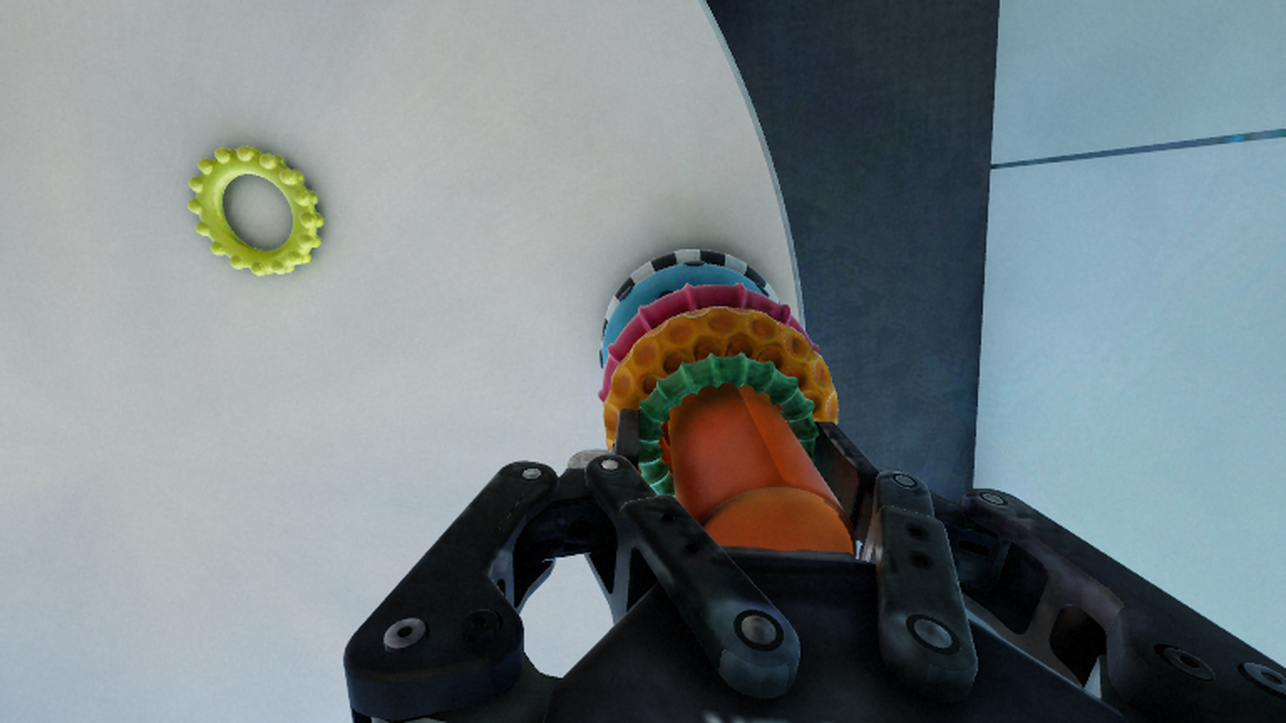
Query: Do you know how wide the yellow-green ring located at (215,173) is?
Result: 0.063 metres
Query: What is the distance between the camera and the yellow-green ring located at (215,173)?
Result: 0.255 metres
